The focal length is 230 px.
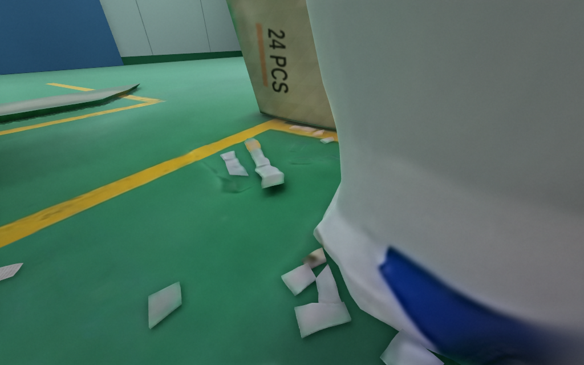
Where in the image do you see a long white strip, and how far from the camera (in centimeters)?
[264, 167], 34.6 centimeters

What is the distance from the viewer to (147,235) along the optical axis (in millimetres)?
243

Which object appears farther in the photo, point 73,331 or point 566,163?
point 73,331

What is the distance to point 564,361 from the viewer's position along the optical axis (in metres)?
0.100

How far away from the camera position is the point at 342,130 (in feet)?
0.513

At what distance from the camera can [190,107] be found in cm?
78.0

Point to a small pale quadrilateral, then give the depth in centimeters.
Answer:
(169,294), 18.0 centimeters

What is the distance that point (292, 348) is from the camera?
0.147 meters

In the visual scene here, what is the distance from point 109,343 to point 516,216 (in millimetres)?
242

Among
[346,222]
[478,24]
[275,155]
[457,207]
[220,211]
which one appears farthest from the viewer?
[275,155]

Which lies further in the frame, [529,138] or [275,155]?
[275,155]

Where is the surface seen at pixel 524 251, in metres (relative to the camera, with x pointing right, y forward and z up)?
(0.093, 0.090, -0.028)

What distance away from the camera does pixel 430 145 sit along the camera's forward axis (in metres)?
0.097

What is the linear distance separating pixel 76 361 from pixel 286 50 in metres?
0.539

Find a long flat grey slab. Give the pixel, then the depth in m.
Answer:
(98, 96), 0.922 m

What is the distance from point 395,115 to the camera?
0.344 ft

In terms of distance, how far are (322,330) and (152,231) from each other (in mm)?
204

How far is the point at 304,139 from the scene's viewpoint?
47.4 centimetres

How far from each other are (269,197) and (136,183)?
21.2 cm

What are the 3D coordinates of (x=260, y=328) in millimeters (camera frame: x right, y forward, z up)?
(-22, 159, -103)
